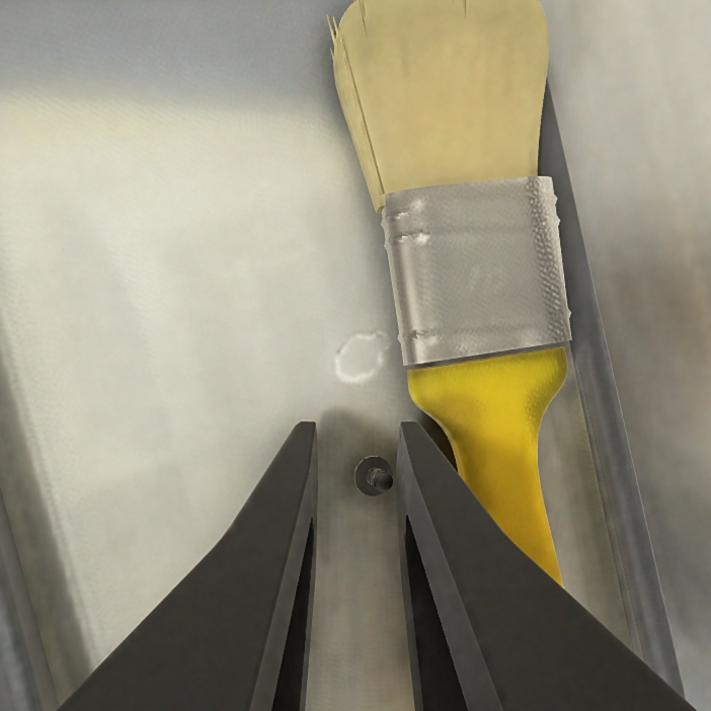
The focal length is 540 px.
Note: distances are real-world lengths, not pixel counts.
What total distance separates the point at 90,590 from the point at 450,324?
0.249ft

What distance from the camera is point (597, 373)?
0.376ft

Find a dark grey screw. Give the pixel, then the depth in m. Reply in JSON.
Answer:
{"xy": [378, 468], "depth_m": 0.101}

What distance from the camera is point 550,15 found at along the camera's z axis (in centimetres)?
13.0

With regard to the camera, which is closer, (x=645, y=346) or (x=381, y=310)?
(x=381, y=310)

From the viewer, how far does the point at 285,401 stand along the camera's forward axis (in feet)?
0.328

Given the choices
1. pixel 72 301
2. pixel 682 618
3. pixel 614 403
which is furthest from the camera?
pixel 682 618

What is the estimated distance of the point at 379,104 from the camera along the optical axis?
9.6 cm

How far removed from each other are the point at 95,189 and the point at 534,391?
0.277 ft

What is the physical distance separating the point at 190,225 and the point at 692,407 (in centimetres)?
11.5

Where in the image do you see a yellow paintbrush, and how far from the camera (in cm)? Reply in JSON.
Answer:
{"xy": [461, 263], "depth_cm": 9.6}

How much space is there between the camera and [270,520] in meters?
0.061

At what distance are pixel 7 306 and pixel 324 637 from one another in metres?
0.081

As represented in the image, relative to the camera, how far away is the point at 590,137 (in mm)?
129

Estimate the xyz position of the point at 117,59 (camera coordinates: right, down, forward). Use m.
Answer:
(-0.041, -0.051, 0.090)

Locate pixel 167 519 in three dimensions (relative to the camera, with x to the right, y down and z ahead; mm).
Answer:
(-33, 29, 94)

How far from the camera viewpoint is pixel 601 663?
0.139ft

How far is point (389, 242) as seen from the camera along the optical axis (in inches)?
3.80

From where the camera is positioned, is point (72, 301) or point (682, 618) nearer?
point (72, 301)
